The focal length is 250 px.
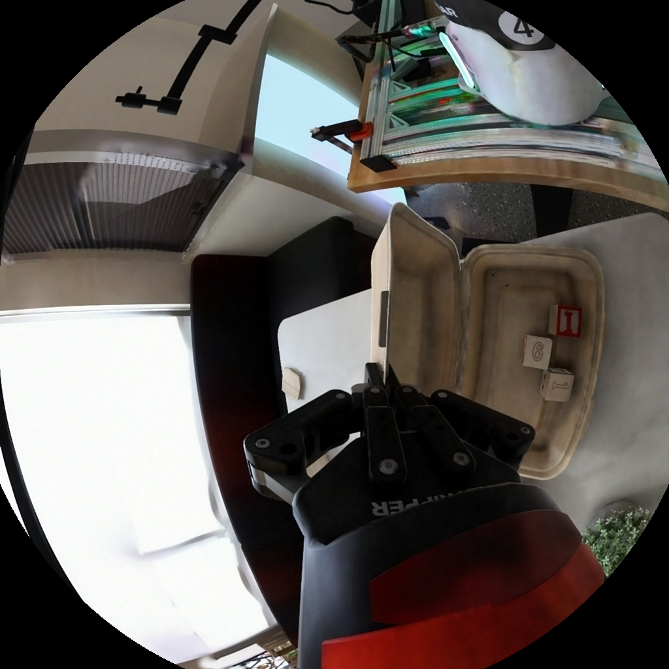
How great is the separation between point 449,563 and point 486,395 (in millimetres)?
292

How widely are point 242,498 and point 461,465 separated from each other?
3.970ft

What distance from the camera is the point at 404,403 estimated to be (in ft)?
0.375

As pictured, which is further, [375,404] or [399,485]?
[375,404]

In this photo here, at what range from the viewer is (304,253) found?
0.918 metres

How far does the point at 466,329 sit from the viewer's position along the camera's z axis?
0.243 meters

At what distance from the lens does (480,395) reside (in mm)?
267

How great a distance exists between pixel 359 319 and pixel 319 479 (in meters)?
0.354

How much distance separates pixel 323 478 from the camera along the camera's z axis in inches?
2.83

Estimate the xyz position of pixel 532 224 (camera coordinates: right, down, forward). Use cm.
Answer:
(76.1, -42.4, 69.7)

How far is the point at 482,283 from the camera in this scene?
0.253 meters

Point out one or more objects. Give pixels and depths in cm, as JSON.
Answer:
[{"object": "light tan wooden block", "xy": [290, 378], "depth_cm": 55.6}]

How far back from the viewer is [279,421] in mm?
97

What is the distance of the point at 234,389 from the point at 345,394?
3.243 ft

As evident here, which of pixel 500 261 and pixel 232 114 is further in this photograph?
pixel 232 114

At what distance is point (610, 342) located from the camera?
15.4 centimetres

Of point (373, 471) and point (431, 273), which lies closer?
point (373, 471)

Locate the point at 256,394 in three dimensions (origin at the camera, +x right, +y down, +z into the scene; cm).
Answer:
(-34.0, 26.3, 104.3)
